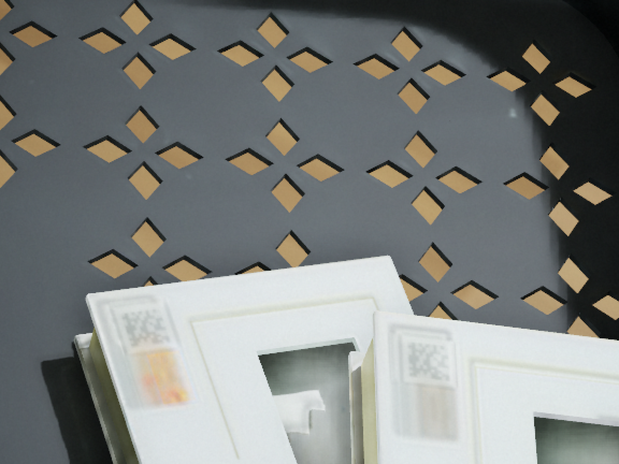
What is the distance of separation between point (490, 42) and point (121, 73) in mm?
81

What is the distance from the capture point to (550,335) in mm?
509

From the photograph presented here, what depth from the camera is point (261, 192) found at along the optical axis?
552 millimetres

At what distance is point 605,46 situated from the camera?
23.53 inches

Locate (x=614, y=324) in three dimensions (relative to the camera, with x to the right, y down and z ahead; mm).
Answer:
(59, 18, 551)

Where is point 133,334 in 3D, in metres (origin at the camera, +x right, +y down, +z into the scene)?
(-0.031, 0.018, 0.507)

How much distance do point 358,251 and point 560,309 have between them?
0.041 m

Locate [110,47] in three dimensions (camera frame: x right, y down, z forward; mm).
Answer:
(-103, -95, 1457)

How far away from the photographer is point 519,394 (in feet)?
1.638

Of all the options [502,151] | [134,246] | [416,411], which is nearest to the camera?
[416,411]

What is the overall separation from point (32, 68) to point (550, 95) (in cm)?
10.8

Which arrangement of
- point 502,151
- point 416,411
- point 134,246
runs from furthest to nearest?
point 502,151
point 134,246
point 416,411

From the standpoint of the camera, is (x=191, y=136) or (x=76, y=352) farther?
(x=191, y=136)

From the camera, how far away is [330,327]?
518 mm

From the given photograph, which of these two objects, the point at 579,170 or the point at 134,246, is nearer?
the point at 134,246

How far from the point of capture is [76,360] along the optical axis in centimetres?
51.8

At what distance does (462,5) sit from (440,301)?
0.080 m

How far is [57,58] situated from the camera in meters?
0.562

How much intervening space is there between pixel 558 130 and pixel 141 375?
122 mm

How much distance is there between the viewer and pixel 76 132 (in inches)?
21.72

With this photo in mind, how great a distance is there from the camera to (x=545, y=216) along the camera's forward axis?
0.565 metres

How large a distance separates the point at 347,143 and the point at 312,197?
17mm

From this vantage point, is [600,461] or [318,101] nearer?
[600,461]
